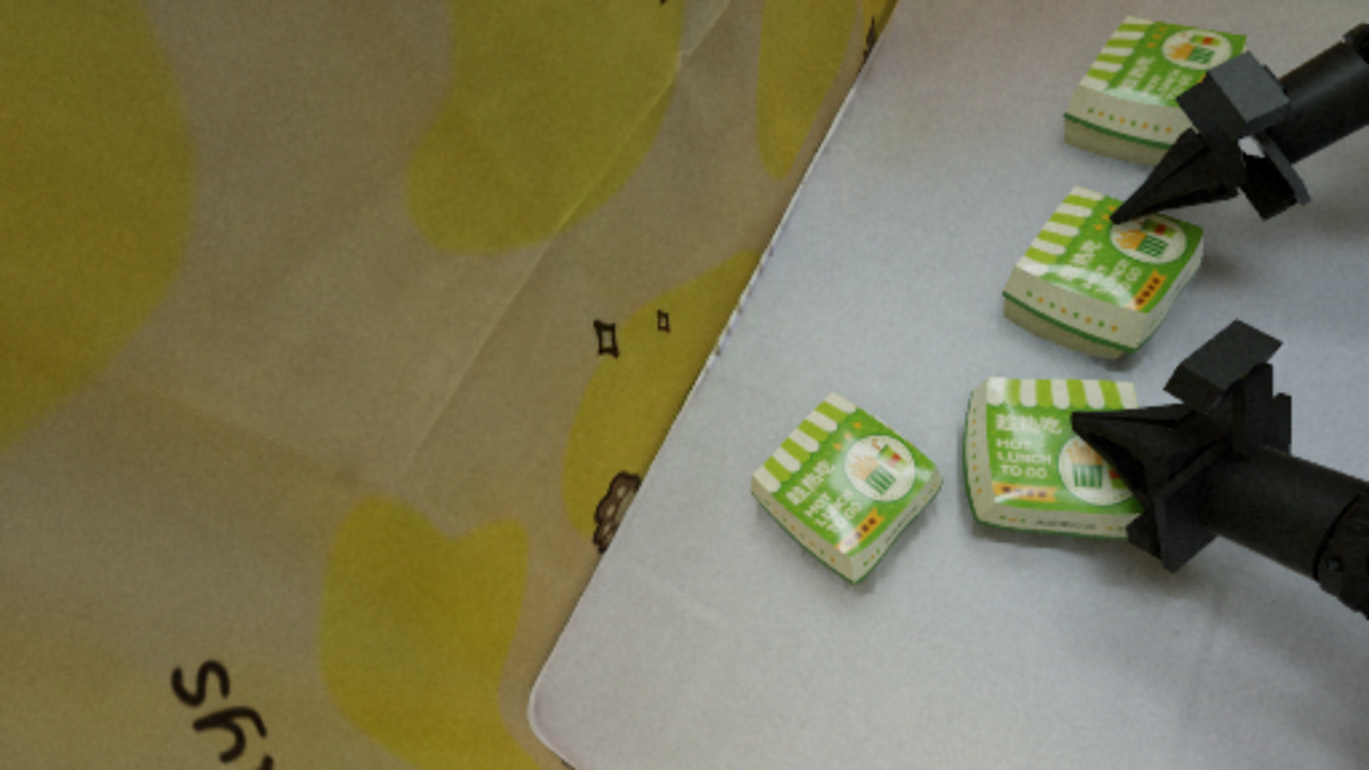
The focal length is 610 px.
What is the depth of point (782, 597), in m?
0.529
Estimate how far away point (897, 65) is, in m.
0.748
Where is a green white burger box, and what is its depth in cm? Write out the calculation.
Location: (840, 506)
Opposite edges: (789, 435), (900, 533)
Size in the image = √((900 - 789)² + (533 - 435)²) = 148 px
Actual size ≈ 11.4 cm
Depth = focal length · actual size / size in the image = 610 · 11.4 / 148 = 47.0 cm
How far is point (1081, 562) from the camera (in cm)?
47.9
